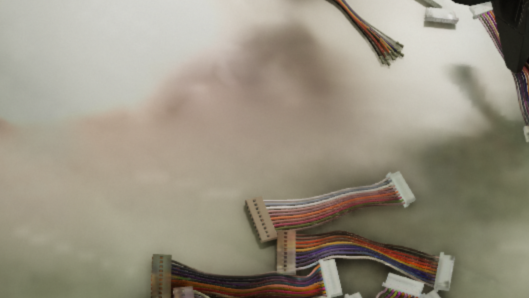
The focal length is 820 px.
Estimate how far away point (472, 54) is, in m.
0.553
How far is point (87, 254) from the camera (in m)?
0.417
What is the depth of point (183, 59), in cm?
48.0
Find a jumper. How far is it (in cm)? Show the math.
Location: (444, 273)
Edge pixels: (277, 248), (452, 268)
Apparent size = sqrt((452 - 277)**2 + (268 - 248)**2) = 176 px
Real size ~ 10.3 cm
Depth = focal length * real size / apparent size = 820 * 10.3 / 176 = 48.0 cm
